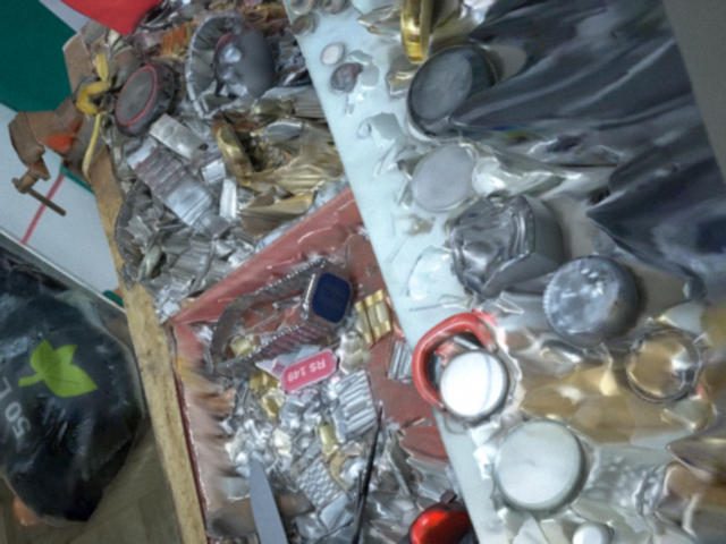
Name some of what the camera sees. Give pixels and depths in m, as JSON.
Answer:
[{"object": "red tray", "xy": [281, 247], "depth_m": 0.852}, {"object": "silver watch case", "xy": [474, 392], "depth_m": 0.667}, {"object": "wide metal bracelet", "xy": [175, 196], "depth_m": 0.927}]

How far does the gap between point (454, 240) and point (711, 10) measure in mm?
170

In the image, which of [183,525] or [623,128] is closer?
[623,128]

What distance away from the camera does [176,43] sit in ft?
3.239

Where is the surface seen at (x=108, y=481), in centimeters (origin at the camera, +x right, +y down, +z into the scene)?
(-36.3, 29.8, 198.1)

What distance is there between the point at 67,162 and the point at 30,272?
3.532 ft

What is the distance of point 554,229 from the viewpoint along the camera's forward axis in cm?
67.3

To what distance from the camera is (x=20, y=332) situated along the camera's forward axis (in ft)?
6.599

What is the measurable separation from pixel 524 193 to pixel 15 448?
138.3cm

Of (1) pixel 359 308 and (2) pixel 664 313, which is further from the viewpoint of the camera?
(1) pixel 359 308

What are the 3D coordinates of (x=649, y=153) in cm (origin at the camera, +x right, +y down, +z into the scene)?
(13.7, -5.7, 66.6)

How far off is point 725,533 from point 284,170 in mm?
396

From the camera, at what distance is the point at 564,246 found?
0.673 meters

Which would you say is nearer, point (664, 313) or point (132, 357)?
point (664, 313)

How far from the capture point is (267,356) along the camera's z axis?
0.830m

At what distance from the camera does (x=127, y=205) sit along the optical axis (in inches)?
38.05

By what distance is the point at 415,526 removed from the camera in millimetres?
708

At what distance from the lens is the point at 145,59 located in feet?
3.274
